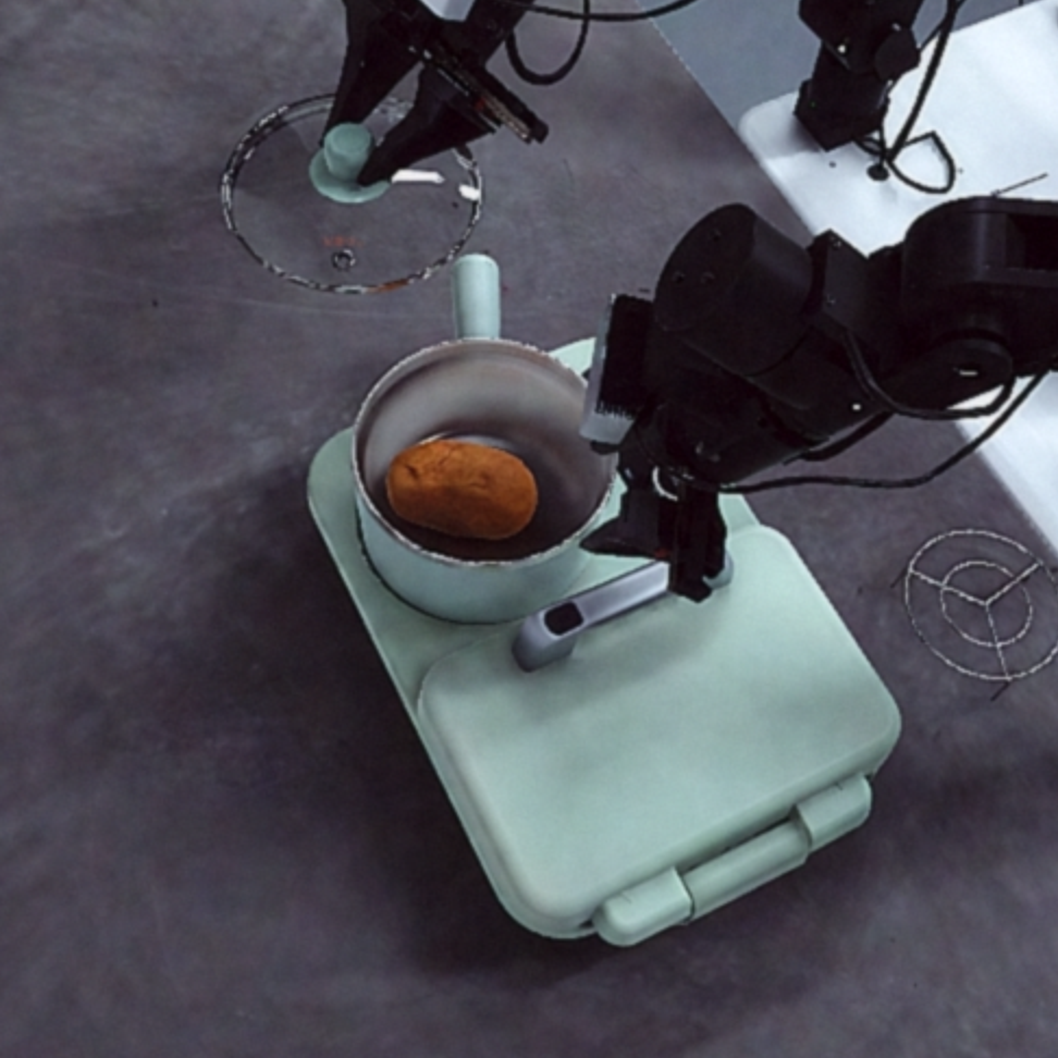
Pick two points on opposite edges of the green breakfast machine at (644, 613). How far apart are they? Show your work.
True span ≈ 25.6 cm
Edge pixels: (416, 724), (789, 543)
Span in the image = √((789 − 416)² + (724 − 543)²) = 415 px
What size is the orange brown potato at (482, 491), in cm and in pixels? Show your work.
True span ≈ 9.4 cm
Edge pixels: (387, 478), (537, 499)
Span in the image = √((537 − 387)² + (499 − 478)²) = 151 px
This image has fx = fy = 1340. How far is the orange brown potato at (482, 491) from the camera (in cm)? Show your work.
Distance = focal length × true span / span in the image = 1340 × 9.4 / 151 = 83.4 cm
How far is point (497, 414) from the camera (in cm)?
88.9
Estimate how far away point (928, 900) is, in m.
0.829
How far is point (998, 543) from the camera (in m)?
0.955
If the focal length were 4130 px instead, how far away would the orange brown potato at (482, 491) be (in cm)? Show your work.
Distance = focal length × true span / span in the image = 4130 × 9.4 / 151 = 257.1 cm
